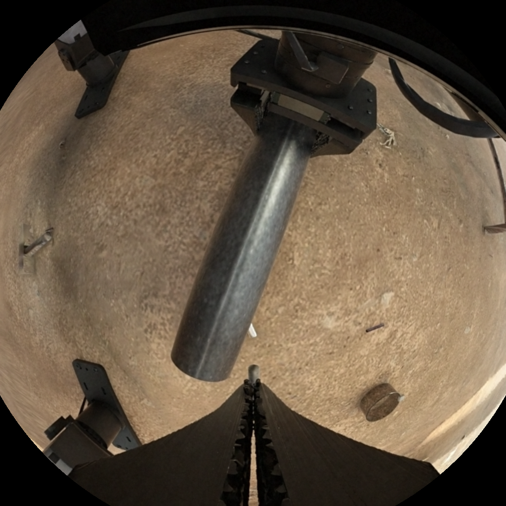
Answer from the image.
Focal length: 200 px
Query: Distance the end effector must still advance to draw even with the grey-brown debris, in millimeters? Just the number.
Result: 99
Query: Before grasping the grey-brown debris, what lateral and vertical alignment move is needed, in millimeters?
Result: 364 left, 56 up
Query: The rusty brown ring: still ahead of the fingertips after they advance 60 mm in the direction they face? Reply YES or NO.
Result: YES
